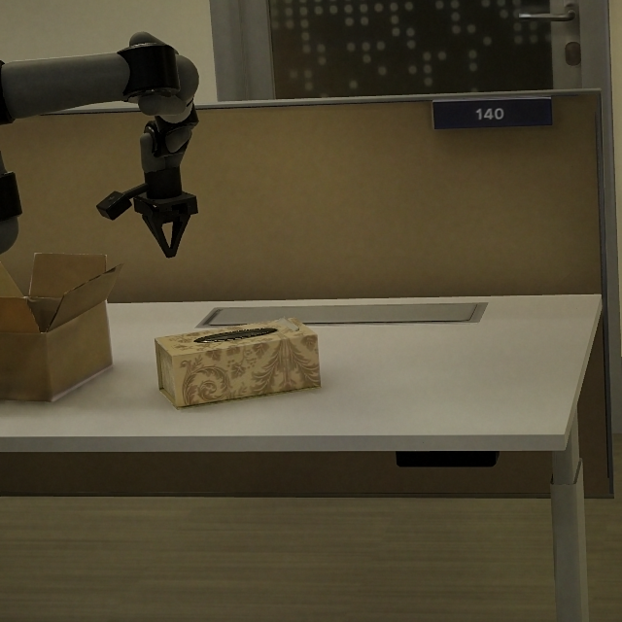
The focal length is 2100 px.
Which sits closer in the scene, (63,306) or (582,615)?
(63,306)

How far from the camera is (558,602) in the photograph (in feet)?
11.69

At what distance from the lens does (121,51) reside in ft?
9.48

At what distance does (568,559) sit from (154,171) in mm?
967

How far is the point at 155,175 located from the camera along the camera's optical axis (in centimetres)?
326.5

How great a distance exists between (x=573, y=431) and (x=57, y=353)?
2.892 ft

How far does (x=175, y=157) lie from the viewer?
326.9 centimetres

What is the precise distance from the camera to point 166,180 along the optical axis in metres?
3.27

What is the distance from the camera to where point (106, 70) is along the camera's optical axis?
9.431 ft

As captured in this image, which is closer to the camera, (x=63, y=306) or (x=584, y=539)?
(x=63, y=306)

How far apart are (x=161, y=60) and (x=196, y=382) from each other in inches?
22.03

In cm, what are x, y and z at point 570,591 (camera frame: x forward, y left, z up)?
(355.3, -43.9, -47.4)

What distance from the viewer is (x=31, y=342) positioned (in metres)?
3.28

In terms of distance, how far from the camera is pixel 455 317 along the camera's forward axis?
11.911 ft

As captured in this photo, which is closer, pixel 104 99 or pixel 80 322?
pixel 104 99

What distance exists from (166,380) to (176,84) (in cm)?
57.5

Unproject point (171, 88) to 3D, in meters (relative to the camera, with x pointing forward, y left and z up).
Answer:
(2.899, 0.192, 0.306)
